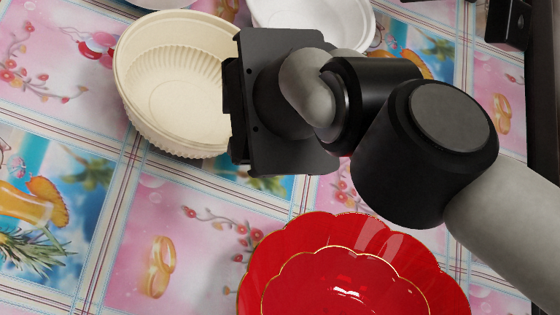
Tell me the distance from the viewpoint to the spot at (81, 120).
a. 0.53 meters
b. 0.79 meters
b
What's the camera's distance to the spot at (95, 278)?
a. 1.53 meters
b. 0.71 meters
b
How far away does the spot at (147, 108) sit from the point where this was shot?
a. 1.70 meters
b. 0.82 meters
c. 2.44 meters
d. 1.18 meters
b
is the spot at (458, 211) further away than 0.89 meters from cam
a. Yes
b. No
b
